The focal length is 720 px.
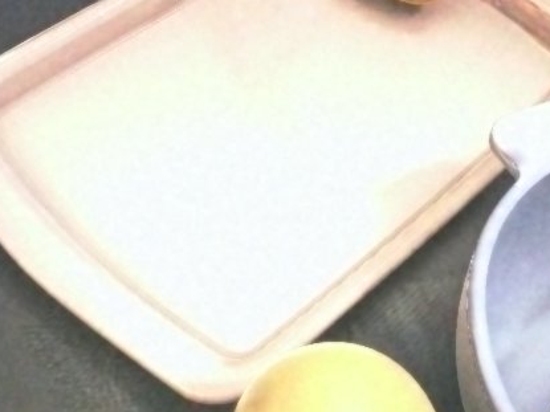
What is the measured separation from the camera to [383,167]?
0.247 meters

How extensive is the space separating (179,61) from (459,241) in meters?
0.122

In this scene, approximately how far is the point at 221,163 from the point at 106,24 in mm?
73

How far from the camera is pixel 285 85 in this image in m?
0.269

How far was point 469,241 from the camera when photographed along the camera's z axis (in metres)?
0.232

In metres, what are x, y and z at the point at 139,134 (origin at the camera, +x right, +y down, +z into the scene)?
(-0.046, -0.024, 0.254)

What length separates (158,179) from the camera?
24.2cm

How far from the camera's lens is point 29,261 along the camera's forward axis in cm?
21.1

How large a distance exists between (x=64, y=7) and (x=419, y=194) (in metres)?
0.158

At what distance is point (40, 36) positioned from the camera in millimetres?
265

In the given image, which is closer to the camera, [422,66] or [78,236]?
[78,236]

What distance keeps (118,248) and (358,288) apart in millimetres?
76

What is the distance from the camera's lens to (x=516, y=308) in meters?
0.204

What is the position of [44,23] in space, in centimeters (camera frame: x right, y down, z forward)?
(-8.7, -6.8, 28.9)

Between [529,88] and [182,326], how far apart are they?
0.158 m

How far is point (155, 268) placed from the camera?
0.729ft

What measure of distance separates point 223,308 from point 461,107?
11.8 cm

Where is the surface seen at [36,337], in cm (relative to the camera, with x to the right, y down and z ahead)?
(-6.8, 3.8, 21.1)

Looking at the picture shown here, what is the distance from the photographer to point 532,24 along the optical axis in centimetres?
28.7
